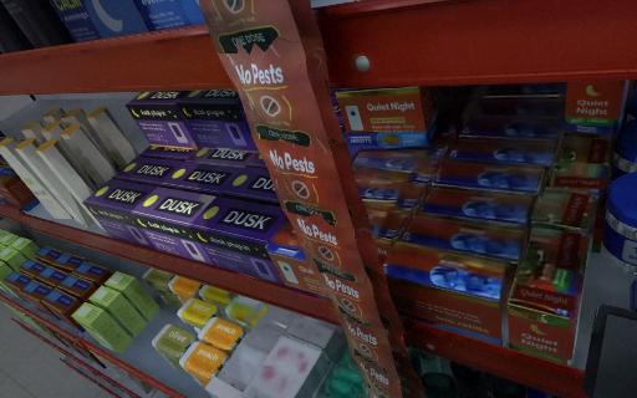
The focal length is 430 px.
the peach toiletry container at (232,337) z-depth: 81.1 cm
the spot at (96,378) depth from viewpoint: 176.9 cm
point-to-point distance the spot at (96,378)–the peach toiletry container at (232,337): 130.6 cm
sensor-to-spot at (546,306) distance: 33.7 cm
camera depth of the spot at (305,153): 27.7 cm
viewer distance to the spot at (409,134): 54.0 cm
